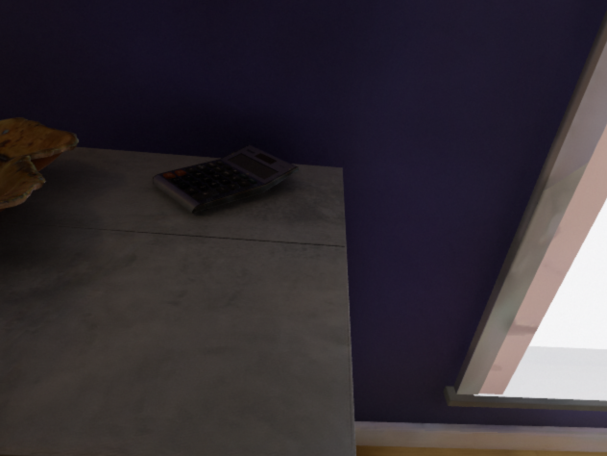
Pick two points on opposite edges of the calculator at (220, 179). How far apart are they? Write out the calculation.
Real span ≈ 14.6 cm
Edge pixels: (170, 196), (283, 160)
Span in the image = √((283 - 170)² + (196 - 160)²) = 119 px
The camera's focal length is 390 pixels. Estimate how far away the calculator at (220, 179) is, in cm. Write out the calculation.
Distance from the camera = focal length × real span / span in the image = 390 × 14.6 / 119 = 47.8 cm
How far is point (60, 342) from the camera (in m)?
0.254
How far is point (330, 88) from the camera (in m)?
0.539
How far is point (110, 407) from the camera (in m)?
0.218
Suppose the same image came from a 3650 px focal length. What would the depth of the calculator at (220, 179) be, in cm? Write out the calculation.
Distance from the camera = focal length × real span / span in the image = 3650 × 14.6 / 119 = 447.8 cm
